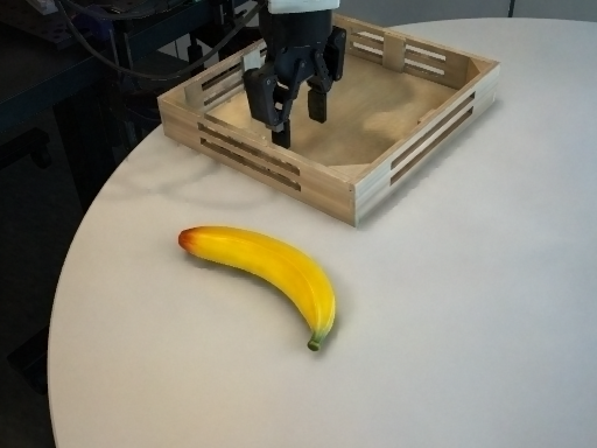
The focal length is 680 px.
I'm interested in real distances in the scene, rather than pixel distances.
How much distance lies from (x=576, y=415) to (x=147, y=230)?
1.401 ft

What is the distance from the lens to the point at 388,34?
2.913 ft

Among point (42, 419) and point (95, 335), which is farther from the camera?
point (42, 419)

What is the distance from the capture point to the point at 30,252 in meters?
1.789

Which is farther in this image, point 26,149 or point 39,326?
point 26,149

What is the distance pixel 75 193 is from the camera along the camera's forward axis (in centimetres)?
197.4

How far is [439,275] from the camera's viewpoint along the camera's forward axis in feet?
2.063

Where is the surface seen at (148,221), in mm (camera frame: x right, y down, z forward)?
(-154, -3, 703)

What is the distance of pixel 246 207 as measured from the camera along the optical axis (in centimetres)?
71.5

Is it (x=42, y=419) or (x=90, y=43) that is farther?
(x=42, y=419)

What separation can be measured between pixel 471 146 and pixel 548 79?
194 mm

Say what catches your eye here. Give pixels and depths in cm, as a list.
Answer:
- wooden tray (345, 151): 77.7 cm
- yellow banana (304, 286): 58.1 cm

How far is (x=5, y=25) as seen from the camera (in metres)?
0.928

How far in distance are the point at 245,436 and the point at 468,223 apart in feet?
1.032

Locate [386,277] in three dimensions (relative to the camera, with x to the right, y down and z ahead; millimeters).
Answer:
(81, 49, 630)

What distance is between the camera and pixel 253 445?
504 mm

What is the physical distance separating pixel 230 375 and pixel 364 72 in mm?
505

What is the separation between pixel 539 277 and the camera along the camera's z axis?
2.044 ft
